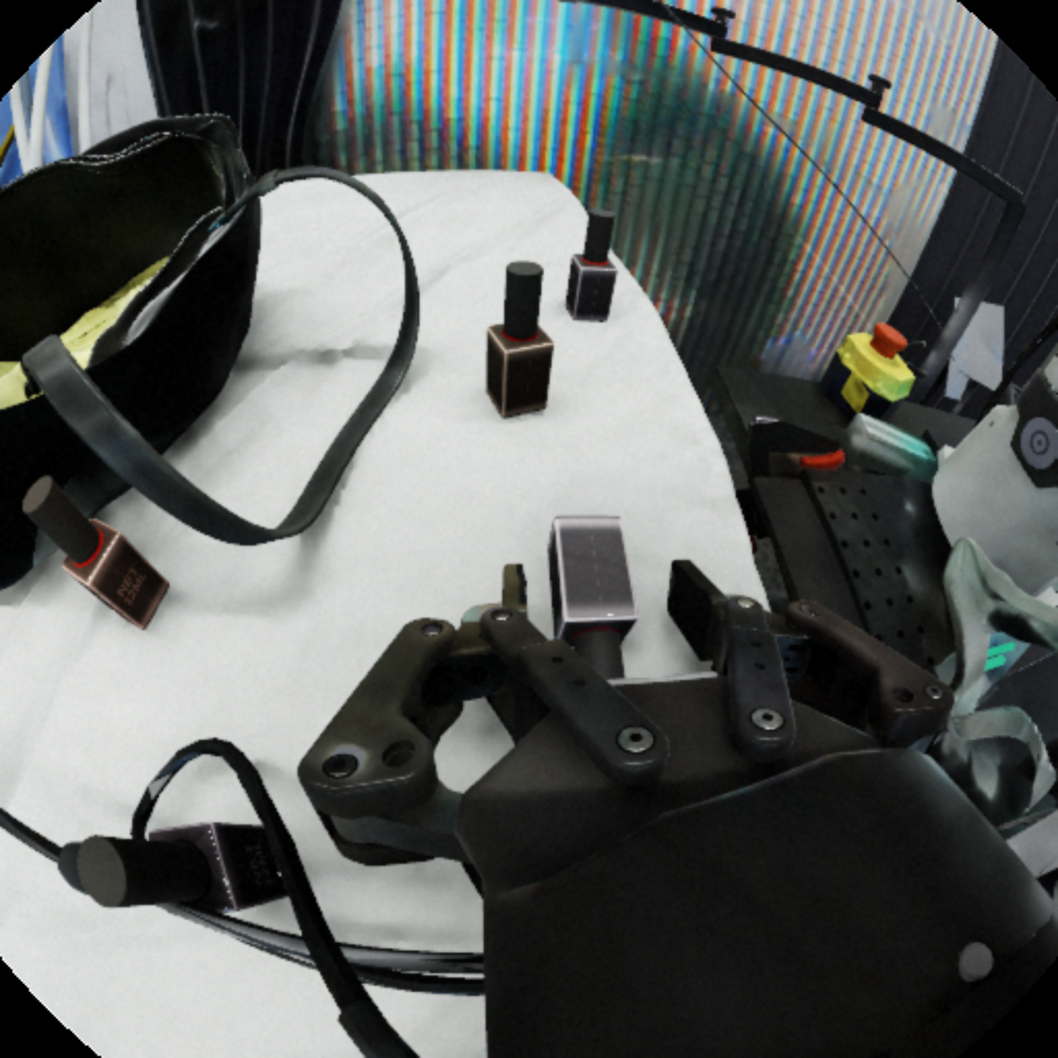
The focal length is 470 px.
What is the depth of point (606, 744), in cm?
7.0
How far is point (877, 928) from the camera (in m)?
0.02
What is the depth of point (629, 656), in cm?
17.5
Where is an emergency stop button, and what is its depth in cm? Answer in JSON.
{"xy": [868, 391], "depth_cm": 37.6}
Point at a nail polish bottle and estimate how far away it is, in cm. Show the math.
Location: (600, 604)
Endpoints: (549, 582), (632, 575)
Apparent size = sqrt((632 - 549)^2 + (582 - 575)^2) = 83 px
Physical size ≈ 3.0 cm
Depth = focal length * physical size / apparent size = 470 * 3.0 / 83 = 17.0 cm
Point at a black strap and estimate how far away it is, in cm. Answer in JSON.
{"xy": [176, 201], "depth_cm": 20.9}
